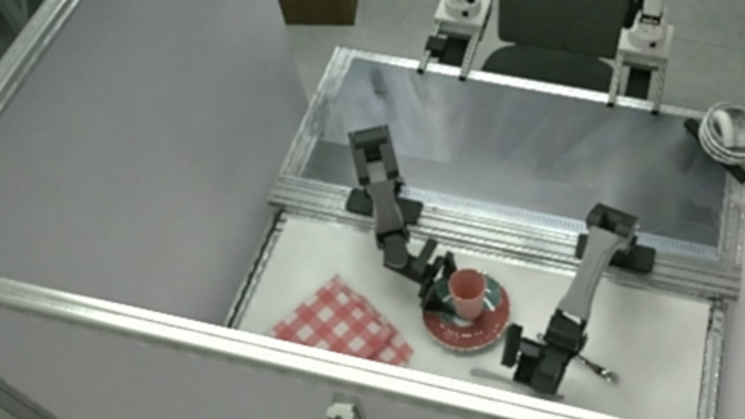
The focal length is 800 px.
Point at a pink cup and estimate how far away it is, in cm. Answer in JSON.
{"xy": [474, 285], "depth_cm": 190.8}
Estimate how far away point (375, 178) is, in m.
1.73
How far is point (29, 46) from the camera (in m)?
1.14
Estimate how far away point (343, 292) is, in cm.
196.7
